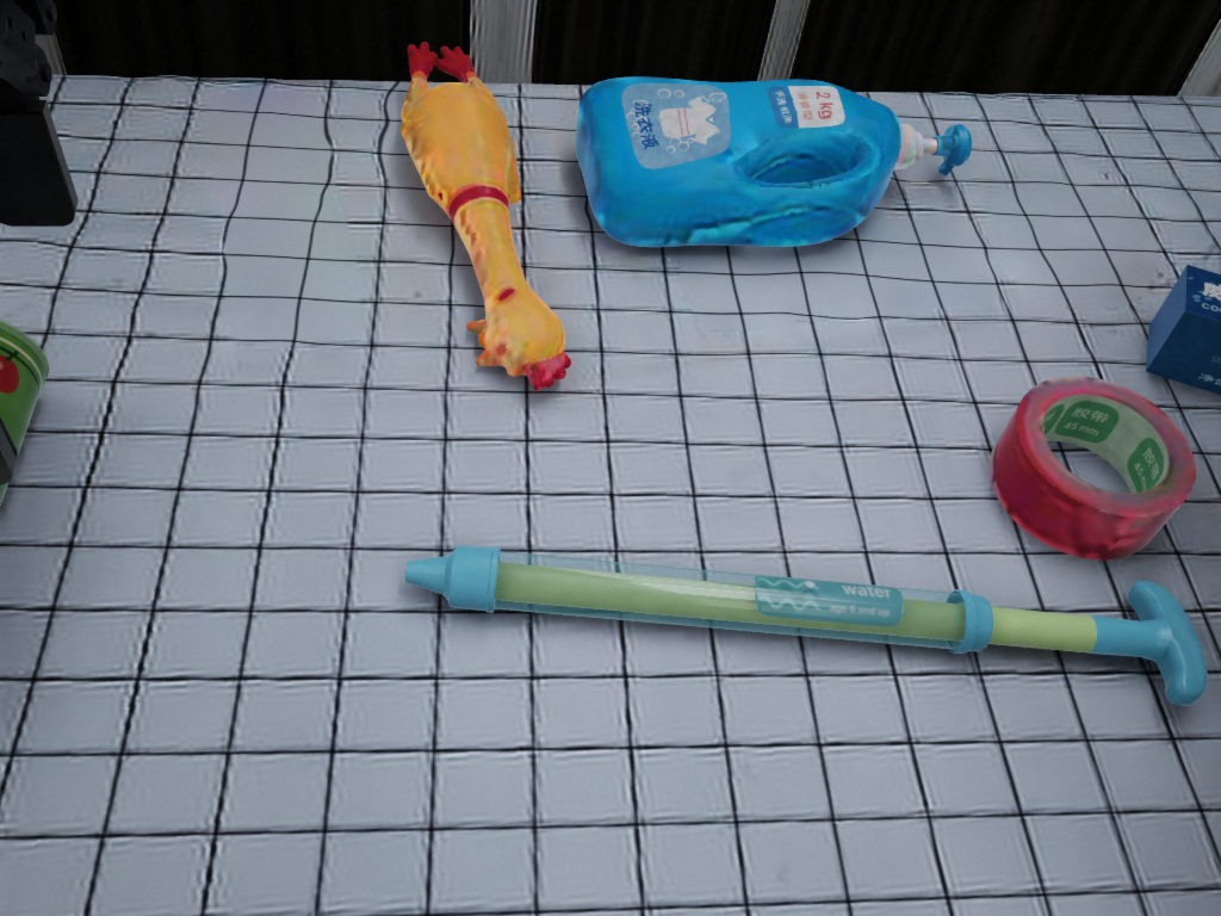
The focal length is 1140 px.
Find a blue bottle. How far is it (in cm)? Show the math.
Position in the image: (665, 192)
Opposite edges: (578, 161), (896, 161)
Size in pixels = 896 − 578 = 318 px
Real size ≈ 22.4 cm
Distance from the camera = focal length × real size / size in pixels = 1140 × 22.4 / 318 = 80.3 cm
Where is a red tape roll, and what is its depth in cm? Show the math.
Position in the image: (1017, 474)
Opposite edges: (1010, 419), (1170, 516)
Size in pixels = √((1170 − 1010)² + (516 − 419)²) = 187 px
Real size ≈ 10.3 cm
Distance from the camera = focal length × real size / size in pixels = 1140 × 10.3 / 187 = 62.8 cm
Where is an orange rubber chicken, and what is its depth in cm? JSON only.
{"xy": [452, 171], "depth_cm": 76.2}
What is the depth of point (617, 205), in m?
0.771
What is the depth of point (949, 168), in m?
0.879
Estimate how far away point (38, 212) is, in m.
0.322
